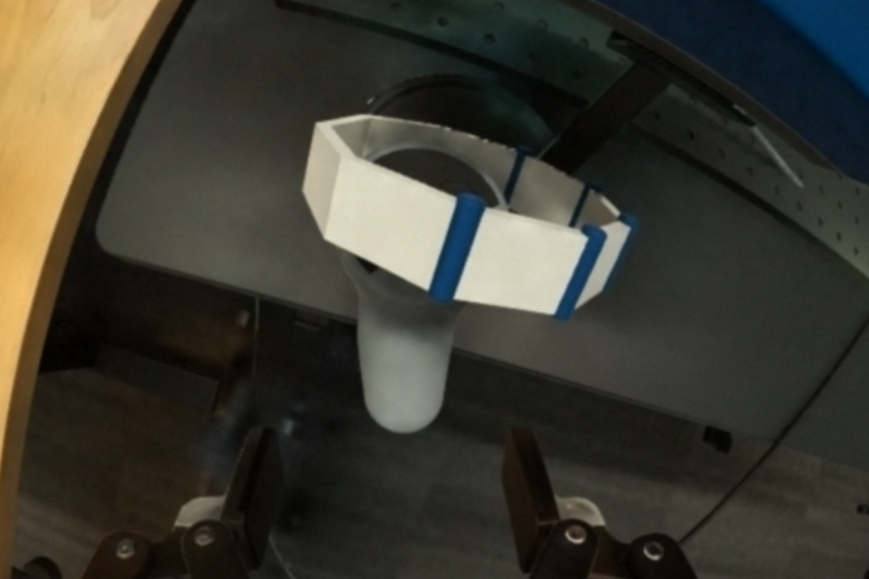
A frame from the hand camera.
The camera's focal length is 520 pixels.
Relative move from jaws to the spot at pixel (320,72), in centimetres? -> The TCP reaches the spot at pixel (320,72) after a tool-frame translation of 3.7 cm to the left, 10.2 cm up and 14.8 cm forward.
